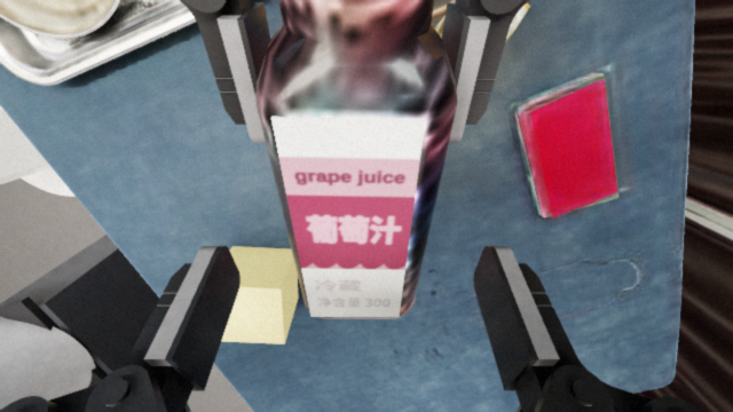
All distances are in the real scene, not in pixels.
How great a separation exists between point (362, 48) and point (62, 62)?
31.4 centimetres

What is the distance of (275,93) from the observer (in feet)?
0.259

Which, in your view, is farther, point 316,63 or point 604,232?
point 604,232

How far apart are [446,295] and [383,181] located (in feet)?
1.034

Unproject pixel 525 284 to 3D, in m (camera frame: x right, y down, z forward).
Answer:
(0.045, 0.022, 0.089)

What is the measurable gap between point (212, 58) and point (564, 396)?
0.121 m

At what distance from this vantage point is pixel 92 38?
10.29 inches

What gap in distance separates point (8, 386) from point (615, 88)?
2.244 feet

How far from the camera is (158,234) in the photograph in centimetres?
34.0

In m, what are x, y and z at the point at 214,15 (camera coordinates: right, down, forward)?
(-0.039, -0.050, 0.081)

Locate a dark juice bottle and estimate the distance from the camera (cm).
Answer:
(362,94), 7.8 cm

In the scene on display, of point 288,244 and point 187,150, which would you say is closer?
point 187,150

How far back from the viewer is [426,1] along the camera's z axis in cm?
7.5

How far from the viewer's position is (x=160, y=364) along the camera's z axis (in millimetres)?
76

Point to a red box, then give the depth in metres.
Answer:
(577,169), 0.293 metres

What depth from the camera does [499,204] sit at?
0.325 meters

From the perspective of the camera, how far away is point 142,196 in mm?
321

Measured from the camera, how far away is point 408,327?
39.6 cm

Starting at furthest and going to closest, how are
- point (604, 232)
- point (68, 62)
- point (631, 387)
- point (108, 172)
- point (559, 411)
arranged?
point (631, 387) → point (604, 232) → point (108, 172) → point (68, 62) → point (559, 411)
